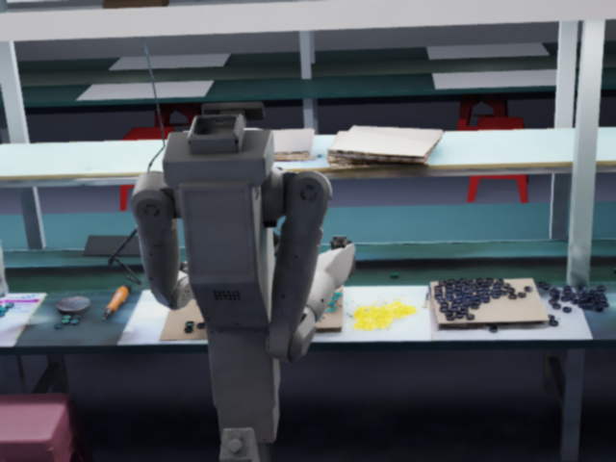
depth of the printed paper sheet at pixel (11, 324)
In meters, please. A rough figure will do.

3.4m.

How far back from the lens is the cardboard sheet at pixel (417, 136)? In meters, please. A rough figure will do.

3.5m.

am i right that the surface at (359, 218) is further from camera than the white board at pixel (407, 325)
True or false?

True.

